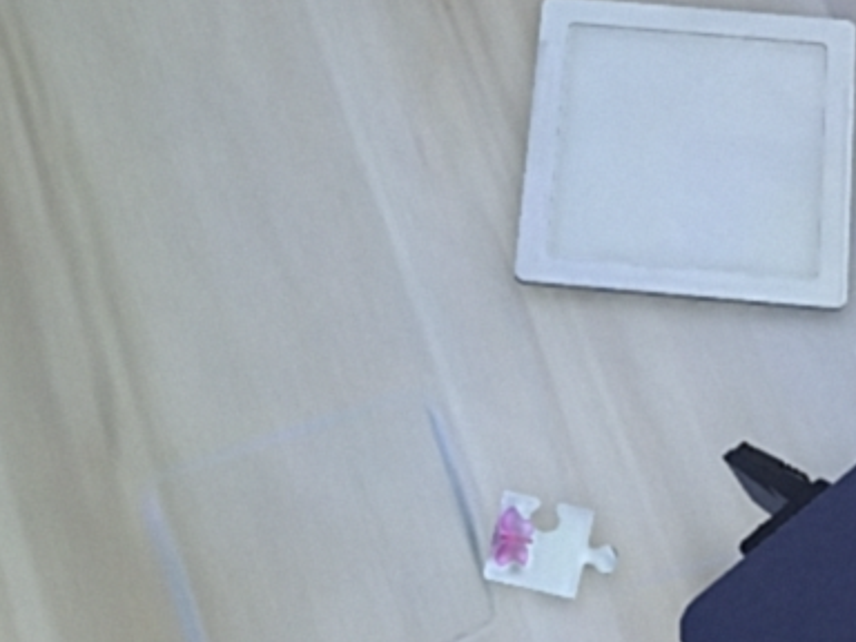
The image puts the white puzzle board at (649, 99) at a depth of 23.3 inches.
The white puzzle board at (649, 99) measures 4.3 inches across.
